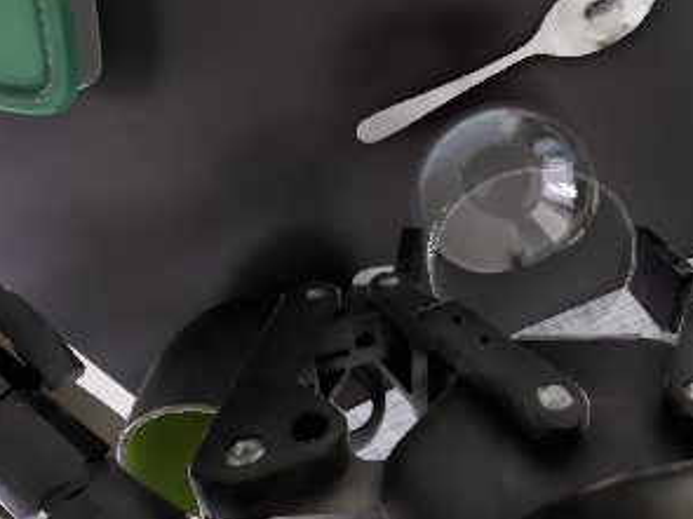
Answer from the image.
Measured from the camera, the point at 116,419 sits behind the point at 480,487 by 533 mm.
The silver spoon at 626,1 has a depth from the camera of 194 mm.
The z-distance from the camera to the point at 661,449 is 62 mm.
Checking the point at 170,5 against the point at 323,412, the farther from the camera turns out to be the point at 170,5.
